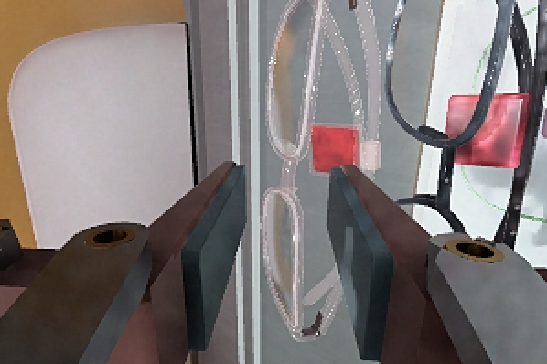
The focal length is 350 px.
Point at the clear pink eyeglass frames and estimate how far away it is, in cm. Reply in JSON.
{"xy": [278, 231], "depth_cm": 14.5}
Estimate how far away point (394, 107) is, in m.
0.120
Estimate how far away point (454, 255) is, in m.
0.040
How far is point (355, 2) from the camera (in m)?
0.115
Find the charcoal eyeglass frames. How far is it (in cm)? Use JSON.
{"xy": [447, 6], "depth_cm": 9.3}
